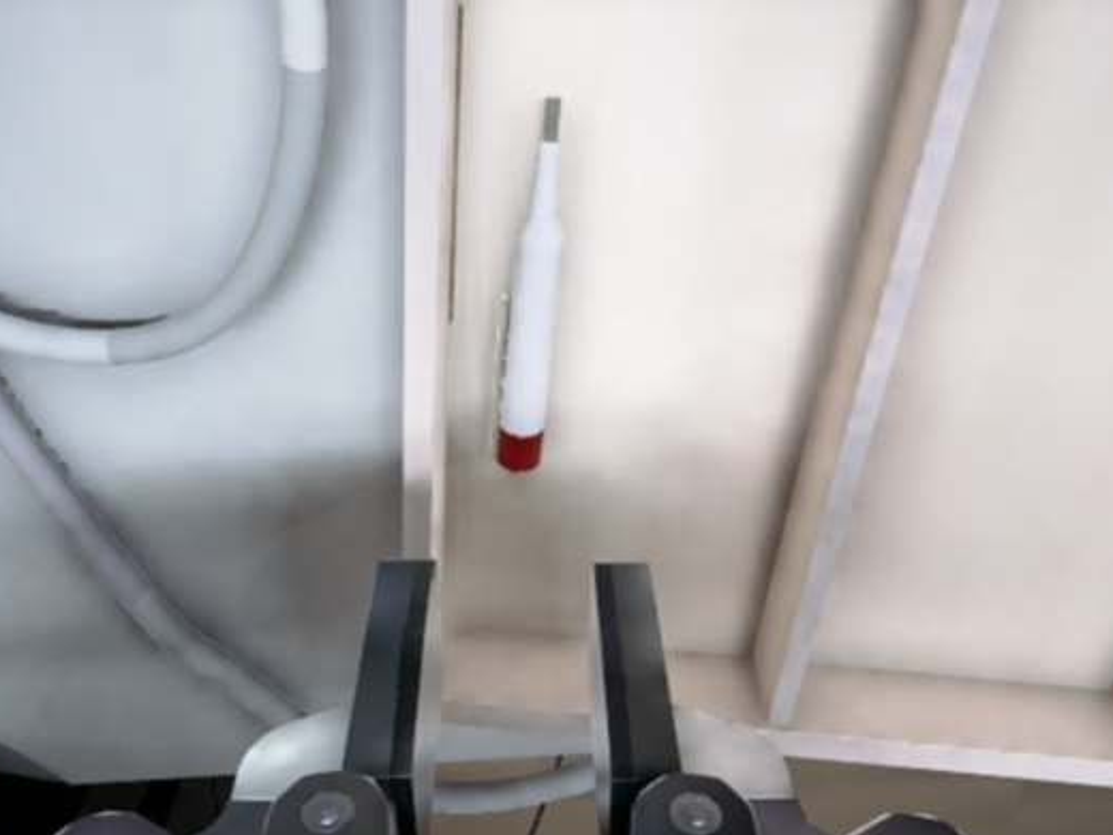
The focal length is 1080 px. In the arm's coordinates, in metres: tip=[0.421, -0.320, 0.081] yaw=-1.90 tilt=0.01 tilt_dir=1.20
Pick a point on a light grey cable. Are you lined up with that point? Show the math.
Light grey cable: pixel (138, 594)
Where the gripper would land: (523, 337)
Error right in the image: about -0.094 m
Error up in the image: about -0.073 m
Image right, in the arm's axes = (cos(yaw), sin(yaw)) = (cos(-1.90), sin(-1.90)) = (-0.323, -0.946)
Image up, in the arm's axes = (-sin(yaw), cos(yaw)) = (0.946, -0.323)
Move = error right * image right + error up * image up = -0.094 * (-0.323, -0.946) + (-0.073) * (0.946, -0.323) = (-0.039, 0.113) m
Target = tip + move = (0.421, -0.320) + (-0.039, 0.113) = (0.382, -0.207) m
Distance to move = sqrt((-0.039)^2 + 0.113^2) = 0.120 m
Lined up (within 0.02 m)? 0.120 >= 0.02, so no
